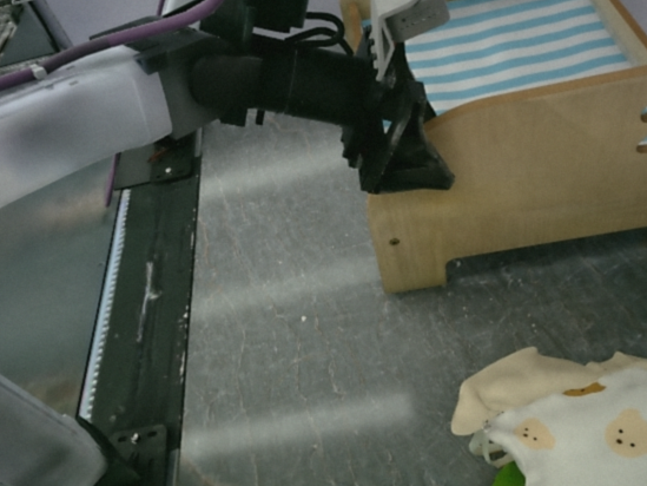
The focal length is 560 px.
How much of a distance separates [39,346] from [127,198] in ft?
0.888

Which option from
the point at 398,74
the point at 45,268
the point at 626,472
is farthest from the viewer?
the point at 45,268

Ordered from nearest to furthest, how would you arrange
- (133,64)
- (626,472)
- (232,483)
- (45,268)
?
(133,64), (626,472), (232,483), (45,268)

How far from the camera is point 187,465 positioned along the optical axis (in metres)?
0.614

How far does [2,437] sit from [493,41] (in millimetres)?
766

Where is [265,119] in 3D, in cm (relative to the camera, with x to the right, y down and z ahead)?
(-9.9, -21.2, 96.5)

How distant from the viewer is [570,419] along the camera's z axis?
1.456ft

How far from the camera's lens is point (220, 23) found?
0.400 m

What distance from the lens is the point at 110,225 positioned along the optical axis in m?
0.875

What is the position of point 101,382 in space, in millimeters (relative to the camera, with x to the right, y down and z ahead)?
(-275, 173, 700)

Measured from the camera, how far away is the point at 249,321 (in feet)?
2.341

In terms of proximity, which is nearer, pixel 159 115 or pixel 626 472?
pixel 159 115

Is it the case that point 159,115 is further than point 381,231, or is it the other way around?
point 381,231

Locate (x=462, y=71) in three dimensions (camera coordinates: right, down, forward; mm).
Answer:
(198, -244, 797)

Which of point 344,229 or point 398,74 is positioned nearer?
point 398,74

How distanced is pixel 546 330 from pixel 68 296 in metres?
0.633

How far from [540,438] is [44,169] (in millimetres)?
401

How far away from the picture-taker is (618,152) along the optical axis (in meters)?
0.530

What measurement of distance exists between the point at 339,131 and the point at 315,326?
35.6 centimetres

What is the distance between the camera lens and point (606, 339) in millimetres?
602

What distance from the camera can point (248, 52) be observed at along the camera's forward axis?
0.392 meters

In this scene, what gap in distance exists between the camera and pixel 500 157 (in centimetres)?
52.8

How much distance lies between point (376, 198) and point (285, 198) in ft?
0.967
